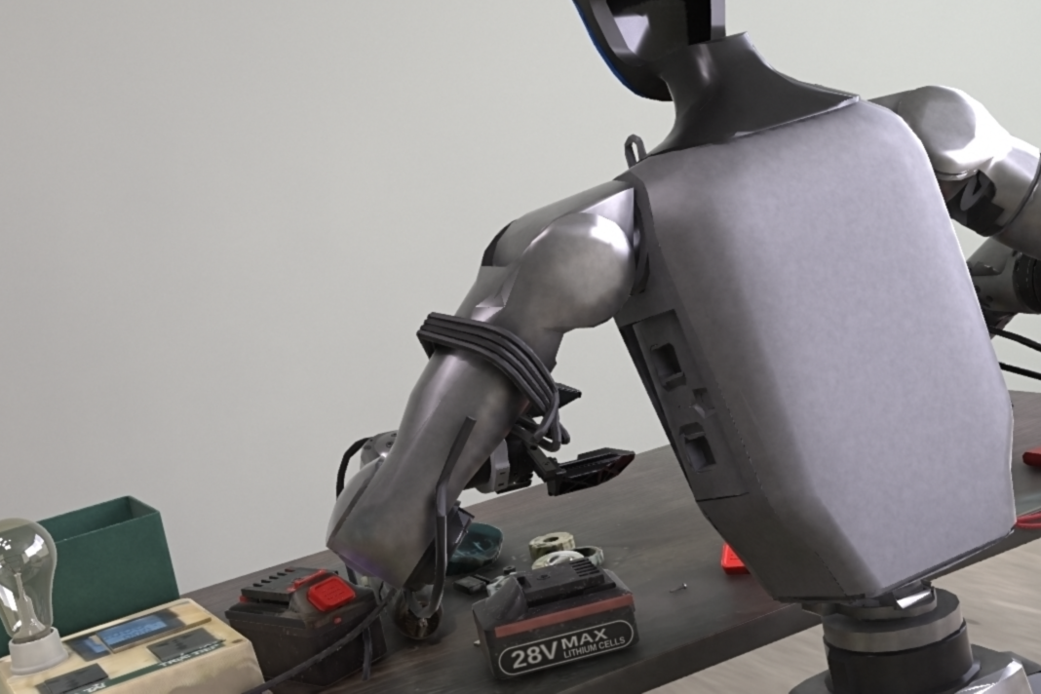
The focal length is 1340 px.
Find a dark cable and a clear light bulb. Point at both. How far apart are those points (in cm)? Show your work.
Dark cable: pixel (347, 639), depth ≈ 97.3 cm
Clear light bulb: pixel (22, 606), depth ≈ 95.6 cm
Offset in the image plane ≈ 23.1 cm
Depth offset = 97.3 − 95.6 = 1.7 cm
Straight-line distance = √(offset in the image plane² + depth offset²) = √(23.1² + 1.7²) = 23.2 cm
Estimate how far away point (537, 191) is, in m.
2.66
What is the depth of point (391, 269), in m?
2.54
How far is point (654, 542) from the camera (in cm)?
116.2
